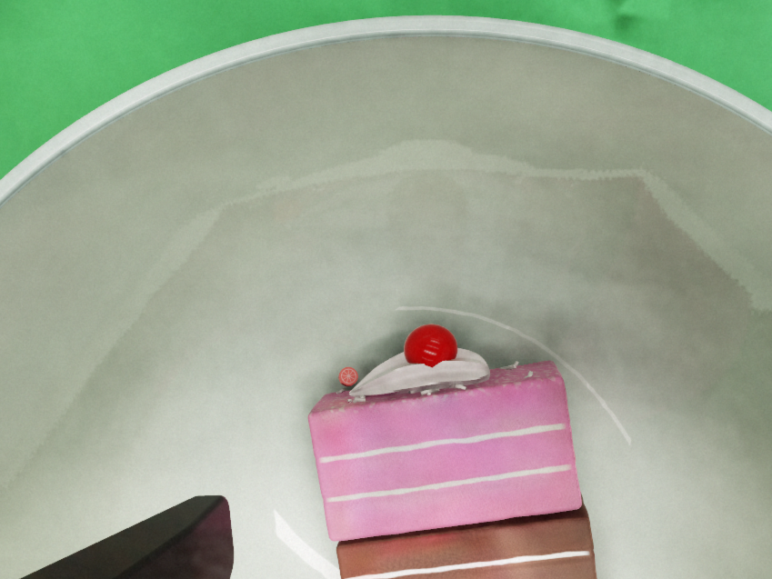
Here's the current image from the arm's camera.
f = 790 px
the pink striped cake at (x=431, y=426) sideways distance from gripper ... 1.3 cm left
the surface at (x=753, y=287) side relative to gripper (left/right) ... right
finger-to-surface at (x=455, y=437) gap ... 8.2 cm
in-hand camera vertical offset from the gripper's centerline to the surface at (x=753, y=287) ... 2.0 cm up
tool tip to the pink striped cake at (x=431, y=426) along axis ... 8.0 cm
